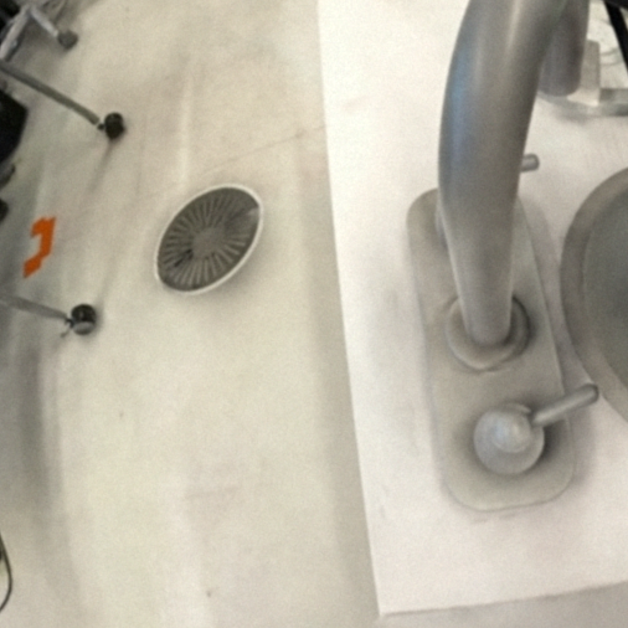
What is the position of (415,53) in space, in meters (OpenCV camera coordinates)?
(0.059, -0.176, 0.294)

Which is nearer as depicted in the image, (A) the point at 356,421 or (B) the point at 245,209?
(A) the point at 356,421

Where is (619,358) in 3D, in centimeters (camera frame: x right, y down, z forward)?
(16.8, 1.9, 23.4)

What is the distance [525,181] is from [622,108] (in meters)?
0.079

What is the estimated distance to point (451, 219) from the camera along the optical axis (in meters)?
0.113

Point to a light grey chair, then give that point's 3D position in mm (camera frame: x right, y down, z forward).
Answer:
[66,37], at (-876, -973, 1393)

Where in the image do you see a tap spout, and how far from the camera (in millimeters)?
(478, 159), 95 millimeters

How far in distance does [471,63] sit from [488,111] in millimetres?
10

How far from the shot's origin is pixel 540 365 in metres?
0.192

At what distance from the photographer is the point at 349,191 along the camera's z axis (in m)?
0.272

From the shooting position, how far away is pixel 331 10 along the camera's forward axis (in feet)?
1.112

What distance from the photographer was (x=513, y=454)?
0.153m

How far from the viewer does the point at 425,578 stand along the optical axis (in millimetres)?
193

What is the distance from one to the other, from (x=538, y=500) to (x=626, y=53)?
0.169 m

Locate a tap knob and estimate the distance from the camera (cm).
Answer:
[510, 428], 14.1 cm

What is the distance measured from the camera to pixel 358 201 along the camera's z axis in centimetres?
26.8

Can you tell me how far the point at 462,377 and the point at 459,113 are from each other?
13.5cm

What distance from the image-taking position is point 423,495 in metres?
0.206

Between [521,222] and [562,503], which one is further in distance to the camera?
[521,222]

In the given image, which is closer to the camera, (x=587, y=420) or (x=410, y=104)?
(x=587, y=420)
